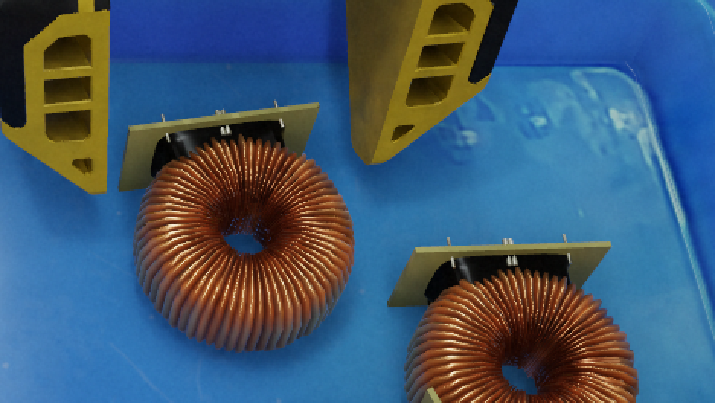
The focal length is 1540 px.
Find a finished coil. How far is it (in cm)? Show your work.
Pixel: (186, 287)
Opposite edges: (215, 111), (266, 350)
Apparent span = sqrt((266 - 215)^2 + (350 - 111)^2) = 244 px
True span ≈ 6.1 cm
Depth = focal length * true span / apparent span = 1540 * 6.1 / 244 = 38.5 cm
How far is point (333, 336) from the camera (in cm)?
39.3
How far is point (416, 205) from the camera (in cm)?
41.9
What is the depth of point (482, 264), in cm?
37.9
